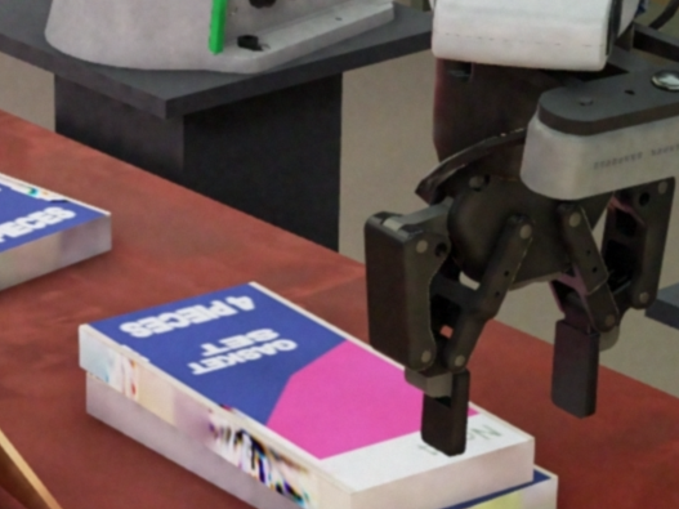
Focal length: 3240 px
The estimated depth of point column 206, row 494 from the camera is 1.42 m.
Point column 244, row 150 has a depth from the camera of 2.01 m.
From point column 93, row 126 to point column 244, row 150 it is 0.10 m.
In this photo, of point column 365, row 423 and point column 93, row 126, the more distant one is point column 93, row 126.
